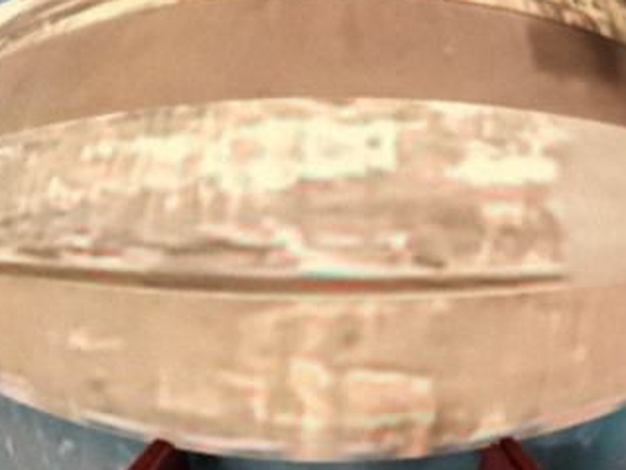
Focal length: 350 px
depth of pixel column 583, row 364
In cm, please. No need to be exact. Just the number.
8
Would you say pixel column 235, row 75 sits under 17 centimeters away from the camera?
yes
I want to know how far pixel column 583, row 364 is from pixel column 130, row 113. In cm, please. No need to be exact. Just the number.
17
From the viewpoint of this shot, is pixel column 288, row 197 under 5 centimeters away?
no
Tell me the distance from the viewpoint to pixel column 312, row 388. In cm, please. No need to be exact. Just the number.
9
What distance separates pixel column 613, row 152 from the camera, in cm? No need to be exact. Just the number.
9
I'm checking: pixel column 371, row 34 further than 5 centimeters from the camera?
yes
